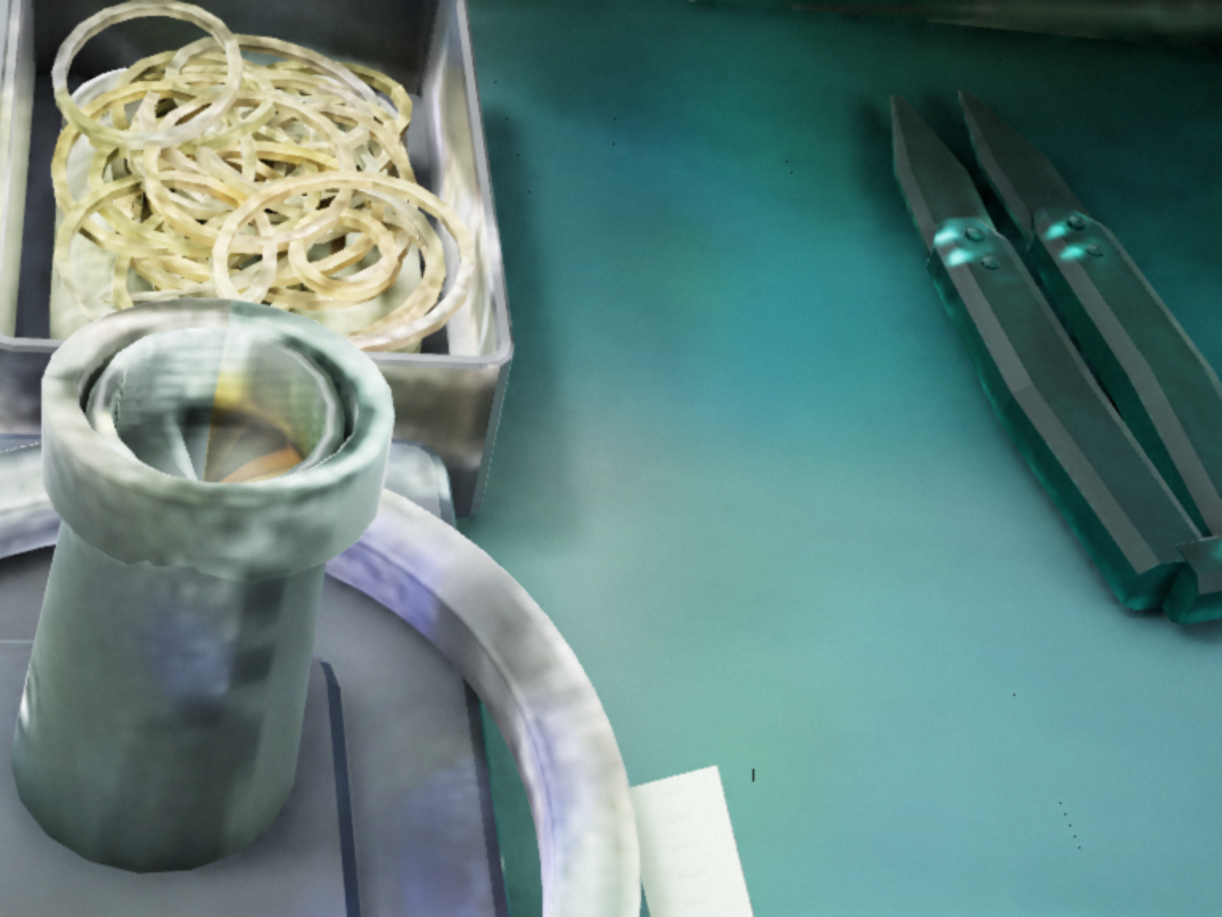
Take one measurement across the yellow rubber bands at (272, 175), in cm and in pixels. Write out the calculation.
Physical span ≈ 4.4 cm
Endpoints: (51, 166), (416, 182)
Apparent span = sqrt((416 - 51)^2 + (182 - 166)^2) = 365 px
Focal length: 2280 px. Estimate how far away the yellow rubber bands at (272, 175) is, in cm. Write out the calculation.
Depth = focal length * physical span / apparent span = 2280 * 4.4 / 365 = 27.5 cm
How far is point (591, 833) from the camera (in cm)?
21.2
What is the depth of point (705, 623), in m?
0.266
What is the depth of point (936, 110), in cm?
34.1
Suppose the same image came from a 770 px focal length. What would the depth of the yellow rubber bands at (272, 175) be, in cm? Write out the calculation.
Depth = focal length * physical span / apparent span = 770 * 4.4 / 365 = 9.3 cm
